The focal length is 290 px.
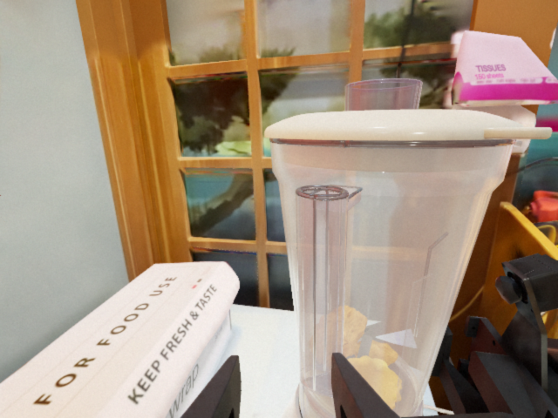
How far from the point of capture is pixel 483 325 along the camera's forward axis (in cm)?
23.6

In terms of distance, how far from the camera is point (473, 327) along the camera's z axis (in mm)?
247

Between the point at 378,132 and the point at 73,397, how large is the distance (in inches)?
13.13

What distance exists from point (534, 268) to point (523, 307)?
0.031 meters

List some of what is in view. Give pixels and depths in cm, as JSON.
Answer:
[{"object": "pink tissue box", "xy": [493, 57], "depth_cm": 40.1}, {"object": "blender lid", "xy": [435, 119], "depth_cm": 11.6}]

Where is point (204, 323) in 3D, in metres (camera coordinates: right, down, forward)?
(-0.099, 0.152, 0.386)

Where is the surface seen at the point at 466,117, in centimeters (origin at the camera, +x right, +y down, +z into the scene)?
(7.7, -3.8, 12.0)

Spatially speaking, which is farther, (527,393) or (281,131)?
(527,393)

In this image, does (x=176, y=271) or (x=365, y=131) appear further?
(x=176, y=271)

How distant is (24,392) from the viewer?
0.904 ft

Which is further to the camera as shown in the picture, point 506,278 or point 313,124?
point 506,278

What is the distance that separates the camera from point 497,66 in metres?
0.402

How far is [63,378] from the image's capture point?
28.7 cm

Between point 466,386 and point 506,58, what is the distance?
1.366ft

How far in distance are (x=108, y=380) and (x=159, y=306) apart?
0.119m

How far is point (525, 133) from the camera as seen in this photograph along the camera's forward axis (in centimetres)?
10.9

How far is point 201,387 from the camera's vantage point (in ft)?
1.399

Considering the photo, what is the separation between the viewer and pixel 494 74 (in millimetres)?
404
